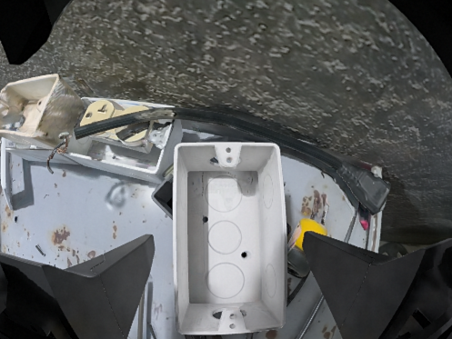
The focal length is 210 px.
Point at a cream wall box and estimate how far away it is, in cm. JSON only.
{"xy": [52, 103], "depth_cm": 12.2}
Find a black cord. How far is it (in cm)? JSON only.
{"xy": [368, 194], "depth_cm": 15.2}
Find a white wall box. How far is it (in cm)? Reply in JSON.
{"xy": [215, 193], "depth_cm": 15.4}
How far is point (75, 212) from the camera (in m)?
0.196
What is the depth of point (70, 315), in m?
0.041
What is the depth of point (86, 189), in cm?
20.0
